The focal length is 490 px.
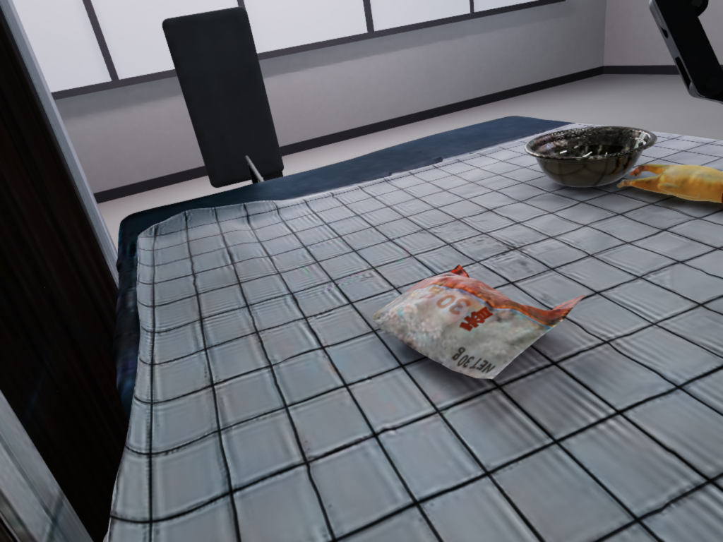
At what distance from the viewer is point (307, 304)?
0.405 meters

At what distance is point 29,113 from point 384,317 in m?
0.919

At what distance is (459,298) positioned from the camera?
0.310 metres

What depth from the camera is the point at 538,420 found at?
254 millimetres

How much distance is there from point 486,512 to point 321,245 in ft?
1.122

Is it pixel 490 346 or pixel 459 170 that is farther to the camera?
pixel 459 170

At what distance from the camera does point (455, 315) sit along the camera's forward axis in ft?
0.992

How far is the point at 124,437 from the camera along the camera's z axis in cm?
103.3

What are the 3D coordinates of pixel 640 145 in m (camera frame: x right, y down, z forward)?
(0.303, -0.137, 0.536)

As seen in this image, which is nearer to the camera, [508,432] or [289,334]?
[508,432]

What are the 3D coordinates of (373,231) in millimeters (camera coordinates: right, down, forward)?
(12, -42, 526)

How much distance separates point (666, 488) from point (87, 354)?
3.290 ft

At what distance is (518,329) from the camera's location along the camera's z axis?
11.07 inches

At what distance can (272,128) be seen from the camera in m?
1.428

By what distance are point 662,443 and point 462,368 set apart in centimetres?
10.0

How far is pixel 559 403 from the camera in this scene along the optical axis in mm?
262

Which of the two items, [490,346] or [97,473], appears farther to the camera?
[97,473]
